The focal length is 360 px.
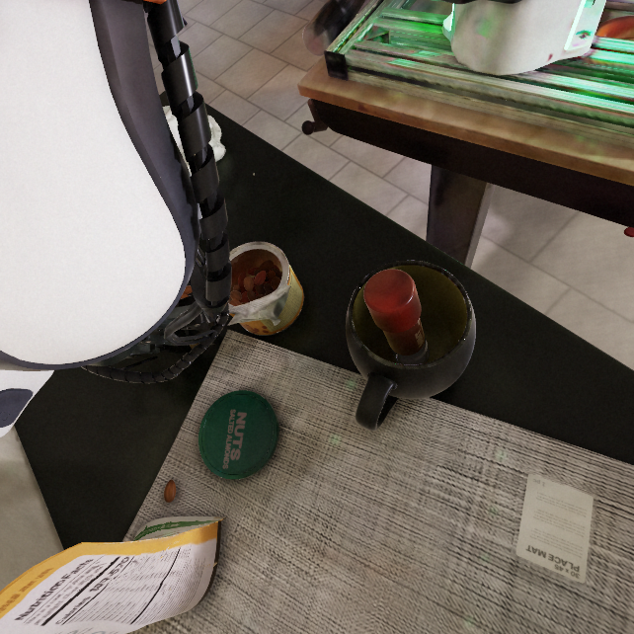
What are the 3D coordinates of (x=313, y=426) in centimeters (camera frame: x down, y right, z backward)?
(10.7, -0.4, -36.2)

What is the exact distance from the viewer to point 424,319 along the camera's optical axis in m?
0.366

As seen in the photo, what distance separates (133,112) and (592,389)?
38.5 cm

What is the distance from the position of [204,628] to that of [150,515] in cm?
10.8

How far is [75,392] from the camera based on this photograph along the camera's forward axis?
1.460ft

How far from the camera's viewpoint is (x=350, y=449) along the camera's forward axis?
34.6 cm

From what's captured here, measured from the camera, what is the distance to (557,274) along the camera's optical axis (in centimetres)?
111.5

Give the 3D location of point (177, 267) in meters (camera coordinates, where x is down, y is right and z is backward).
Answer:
(-0.018, -0.051, -0.130)

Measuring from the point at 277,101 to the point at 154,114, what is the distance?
6.317 ft

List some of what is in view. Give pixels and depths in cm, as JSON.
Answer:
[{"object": "green lid", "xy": [244, 425], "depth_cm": 37.1}]

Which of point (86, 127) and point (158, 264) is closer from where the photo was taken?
point (86, 127)

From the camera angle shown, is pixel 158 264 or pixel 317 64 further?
pixel 317 64

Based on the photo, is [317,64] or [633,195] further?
[317,64]

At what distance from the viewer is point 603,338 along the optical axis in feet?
3.341

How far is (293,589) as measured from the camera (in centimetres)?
31.3

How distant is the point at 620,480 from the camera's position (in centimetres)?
29.3

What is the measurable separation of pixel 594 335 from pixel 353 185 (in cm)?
93.9

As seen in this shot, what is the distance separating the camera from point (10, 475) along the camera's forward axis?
39.6 centimetres
